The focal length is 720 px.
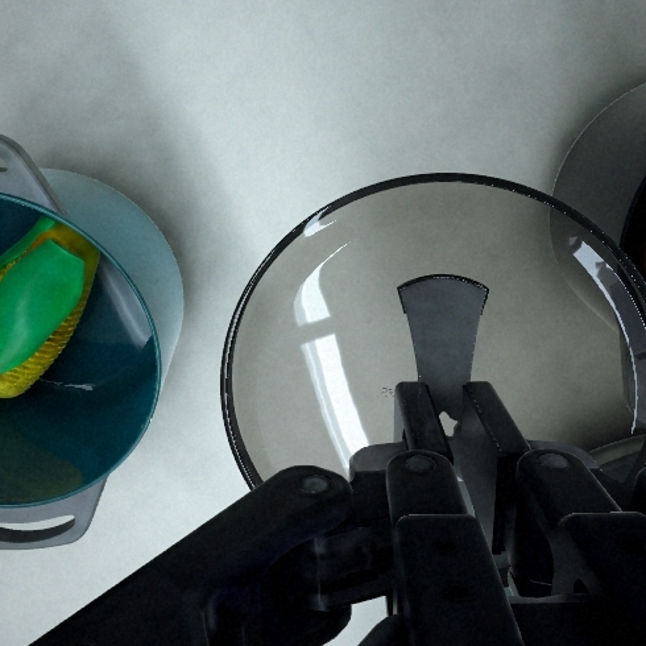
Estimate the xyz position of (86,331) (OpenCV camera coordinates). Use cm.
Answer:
(-10.5, 0.4, 32.0)

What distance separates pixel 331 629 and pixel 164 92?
0.758 ft

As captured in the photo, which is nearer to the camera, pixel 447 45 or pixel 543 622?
pixel 543 622

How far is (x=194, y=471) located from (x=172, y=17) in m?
0.20

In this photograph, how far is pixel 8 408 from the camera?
0.31 metres

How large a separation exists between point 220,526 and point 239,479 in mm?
249

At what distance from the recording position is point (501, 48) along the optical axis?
287 mm

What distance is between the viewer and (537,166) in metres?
0.30

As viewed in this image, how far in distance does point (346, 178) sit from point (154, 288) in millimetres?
98

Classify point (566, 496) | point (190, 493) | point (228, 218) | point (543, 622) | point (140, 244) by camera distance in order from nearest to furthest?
point (543, 622) < point (566, 496) < point (140, 244) < point (228, 218) < point (190, 493)

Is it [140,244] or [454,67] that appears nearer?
[140,244]

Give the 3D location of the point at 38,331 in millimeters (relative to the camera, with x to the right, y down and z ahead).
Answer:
(-108, 3, 276)

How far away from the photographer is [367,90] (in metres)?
0.29

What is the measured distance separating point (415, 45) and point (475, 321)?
16.3 cm

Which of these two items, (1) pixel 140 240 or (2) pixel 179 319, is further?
(2) pixel 179 319

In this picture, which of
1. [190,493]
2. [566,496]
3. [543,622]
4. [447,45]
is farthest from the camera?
[190,493]

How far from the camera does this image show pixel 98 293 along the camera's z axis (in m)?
0.31

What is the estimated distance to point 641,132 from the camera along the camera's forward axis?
9.60 inches

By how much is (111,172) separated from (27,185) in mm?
81

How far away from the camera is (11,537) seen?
0.26m

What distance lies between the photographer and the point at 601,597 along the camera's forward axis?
90 mm

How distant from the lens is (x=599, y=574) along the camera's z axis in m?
0.09

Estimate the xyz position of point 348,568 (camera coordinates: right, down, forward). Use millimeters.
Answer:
(4, 40, 118)
